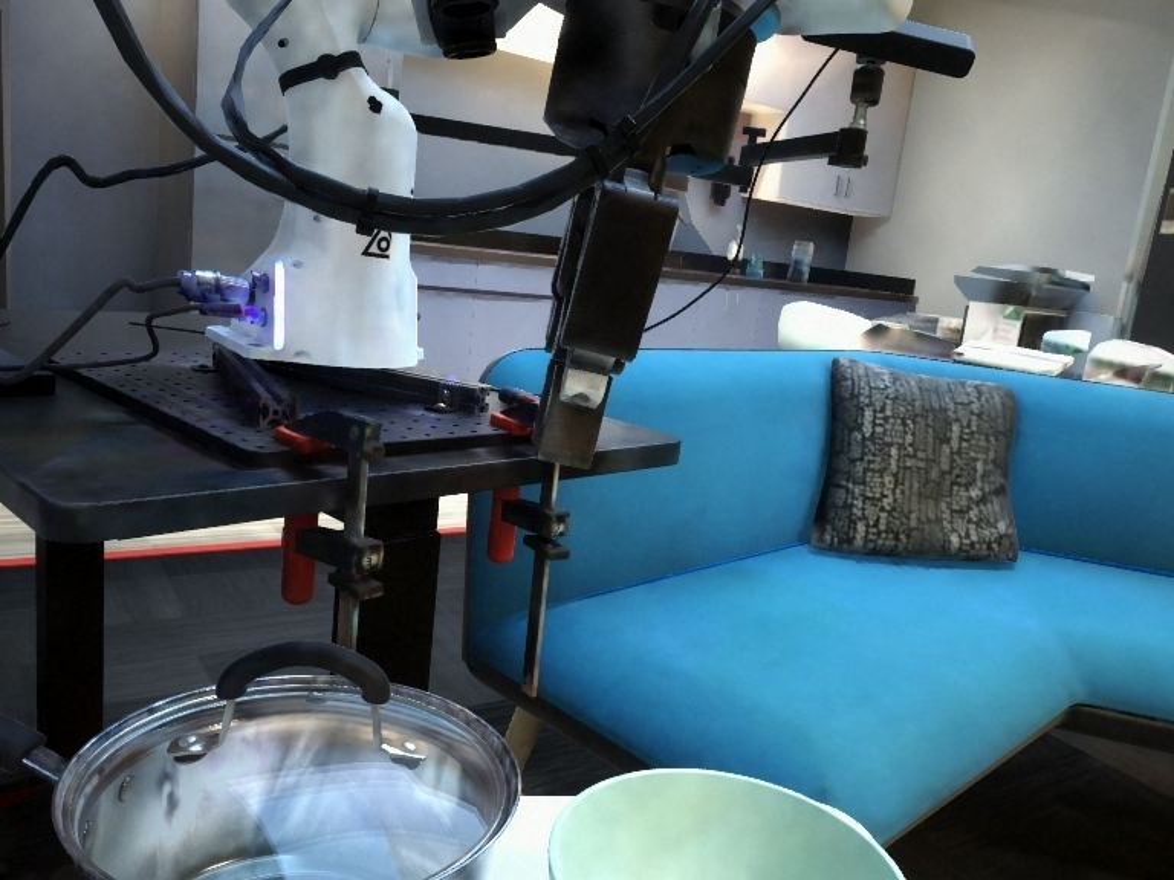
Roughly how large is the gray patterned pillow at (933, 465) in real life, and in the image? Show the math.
Real span ≈ 34.2 cm
Edges: (828, 453), (1008, 475)
Span in pixels = √((1008 - 828)² + (475 - 453)²) = 181 px
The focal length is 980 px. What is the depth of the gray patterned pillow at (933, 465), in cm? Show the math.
Distance = focal length · real span / span in pixels = 980 · 34.2 / 181 = 185.2 cm
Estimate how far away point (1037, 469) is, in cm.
187.1
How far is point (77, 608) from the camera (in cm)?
144.0
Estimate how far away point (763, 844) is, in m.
0.469
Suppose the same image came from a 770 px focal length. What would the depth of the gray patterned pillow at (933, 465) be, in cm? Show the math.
Distance = focal length · real span / span in pixels = 770 · 34.2 / 181 = 145.5 cm
